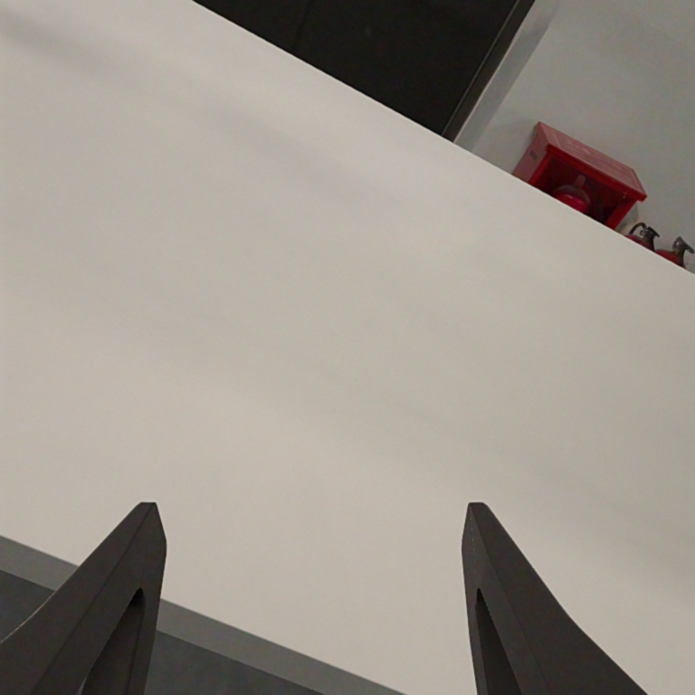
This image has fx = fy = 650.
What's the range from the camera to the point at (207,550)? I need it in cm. 29 cm
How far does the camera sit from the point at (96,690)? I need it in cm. 11 cm
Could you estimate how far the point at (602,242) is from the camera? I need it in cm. 87 cm
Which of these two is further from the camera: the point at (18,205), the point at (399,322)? The point at (399,322)
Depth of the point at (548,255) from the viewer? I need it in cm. 74 cm
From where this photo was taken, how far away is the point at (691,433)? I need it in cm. 58 cm
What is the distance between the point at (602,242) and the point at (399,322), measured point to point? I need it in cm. 49 cm
